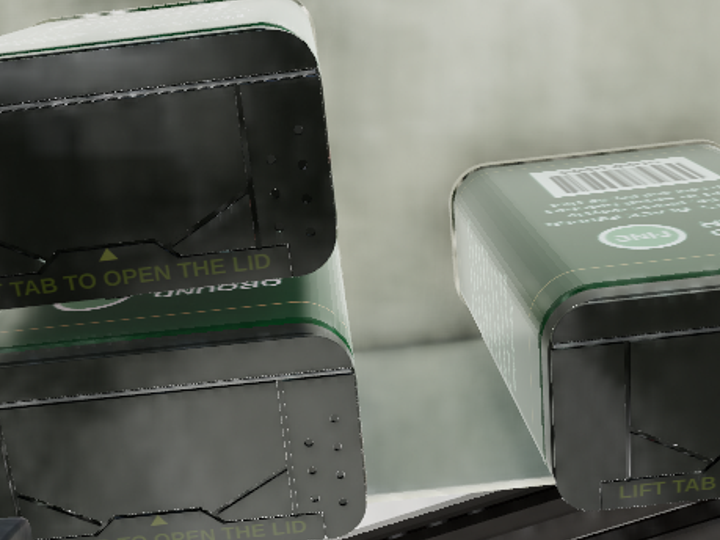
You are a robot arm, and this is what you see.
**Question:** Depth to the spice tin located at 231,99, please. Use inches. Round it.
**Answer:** 4

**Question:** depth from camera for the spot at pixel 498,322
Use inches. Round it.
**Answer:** 6

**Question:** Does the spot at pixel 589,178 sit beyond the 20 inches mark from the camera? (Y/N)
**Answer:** N

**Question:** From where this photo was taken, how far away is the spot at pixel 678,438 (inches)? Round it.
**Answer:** 5

